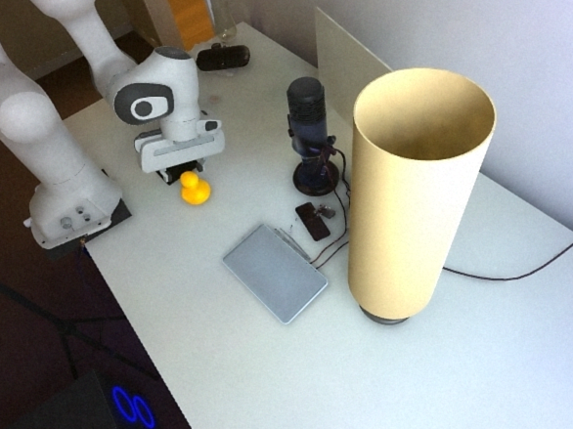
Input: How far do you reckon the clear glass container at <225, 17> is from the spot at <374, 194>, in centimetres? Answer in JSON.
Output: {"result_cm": 107}
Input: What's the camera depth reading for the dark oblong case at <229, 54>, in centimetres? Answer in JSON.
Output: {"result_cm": 125}
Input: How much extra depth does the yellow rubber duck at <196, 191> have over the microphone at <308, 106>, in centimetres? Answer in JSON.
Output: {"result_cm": 23}
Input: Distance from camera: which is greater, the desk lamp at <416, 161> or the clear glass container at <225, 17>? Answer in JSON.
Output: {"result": "clear glass container"}
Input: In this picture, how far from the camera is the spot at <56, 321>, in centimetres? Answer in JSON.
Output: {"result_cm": 120}
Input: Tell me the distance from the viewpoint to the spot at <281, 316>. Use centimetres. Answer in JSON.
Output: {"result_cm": 81}
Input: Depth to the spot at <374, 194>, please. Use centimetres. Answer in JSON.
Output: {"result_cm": 45}
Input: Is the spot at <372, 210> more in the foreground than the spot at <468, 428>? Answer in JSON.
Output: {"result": true}
